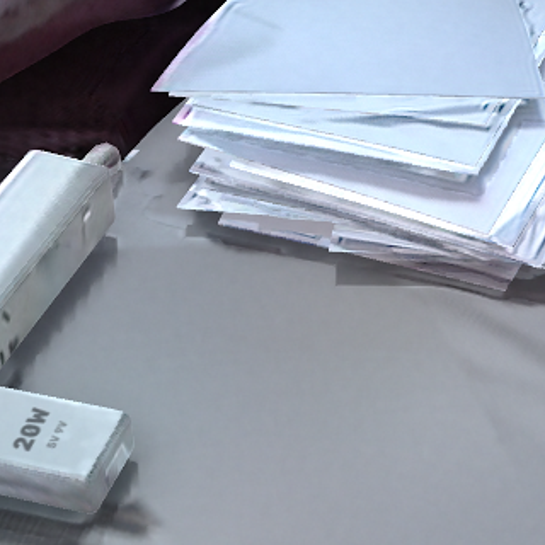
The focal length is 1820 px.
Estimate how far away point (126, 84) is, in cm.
80.5
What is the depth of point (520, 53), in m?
0.782
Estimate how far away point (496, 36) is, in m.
0.792
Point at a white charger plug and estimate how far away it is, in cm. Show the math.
Position in the image: (28, 424)
Endpoints: (42, 504), (63, 398)
Span in pixels = sqrt((63 - 42)^2 + (504 - 398)^2) = 108 px
Real span ≈ 3.9 cm
Distance = focal length * real span / span in pixels = 1820 * 3.9 / 108 = 65.7 cm
